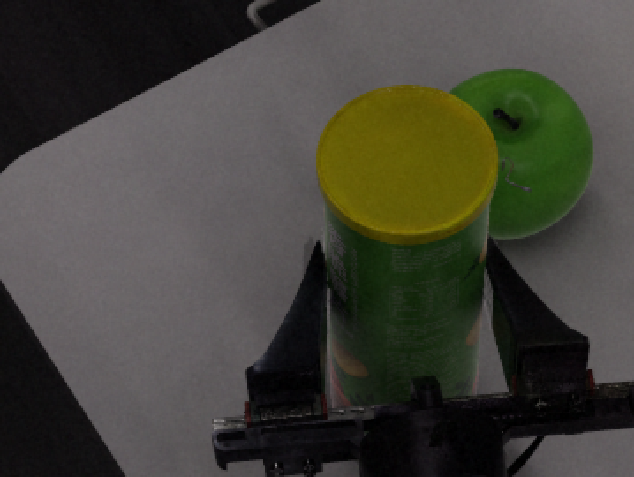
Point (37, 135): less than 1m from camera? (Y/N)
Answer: N
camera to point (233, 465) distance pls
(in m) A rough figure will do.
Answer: Its depth is about 1.07m.
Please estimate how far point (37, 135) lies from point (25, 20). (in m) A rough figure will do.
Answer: The distance is about 0.12m.
